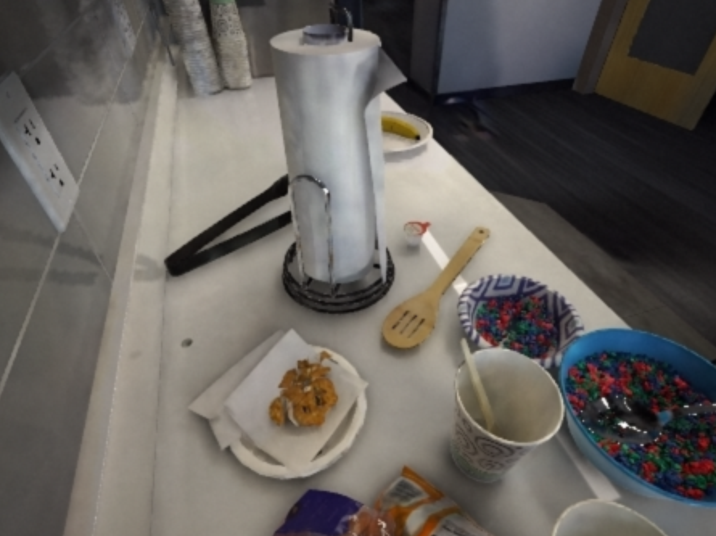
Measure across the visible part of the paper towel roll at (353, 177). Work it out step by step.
True span ≈ 29.1 cm
Edges: (333, 24), (367, 273)
Span in the image = sqrt((367 - 333)^2 + (273 - 24)^2) = 251 px
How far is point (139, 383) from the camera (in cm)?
40.5
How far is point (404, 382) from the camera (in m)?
0.469
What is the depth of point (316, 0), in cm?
119.9
